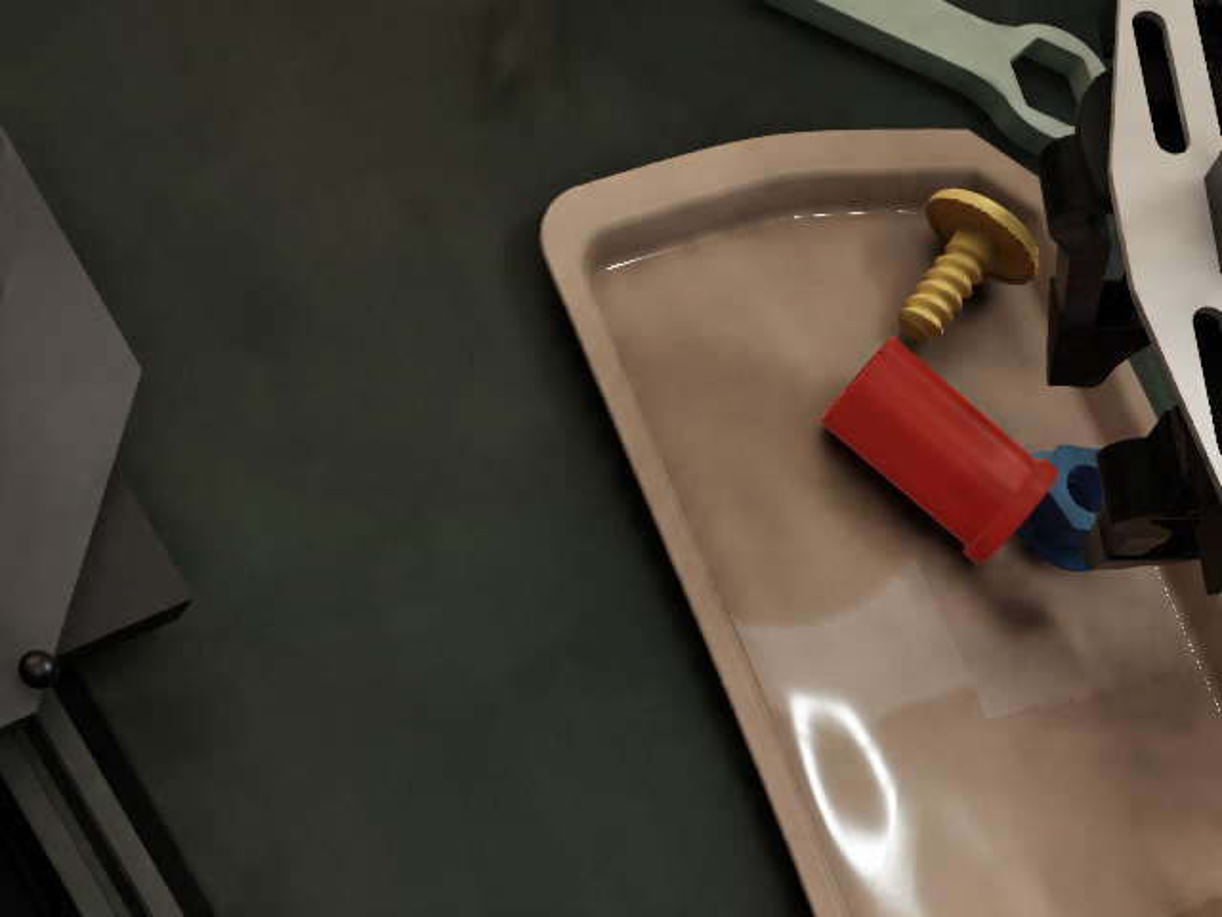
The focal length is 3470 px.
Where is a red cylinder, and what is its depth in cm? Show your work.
Location: (932, 470)
Opposite edges: (857, 374), (1023, 522)
Size in the image = √((1023 - 857)² + (522 - 374)²) = 222 px
Actual size ≈ 5.3 cm
Distance = focal length × actual size / size in the image = 3470 × 5.3 / 222 = 82.8 cm
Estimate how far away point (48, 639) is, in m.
0.705
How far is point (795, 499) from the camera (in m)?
0.833
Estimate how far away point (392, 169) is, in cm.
83.4
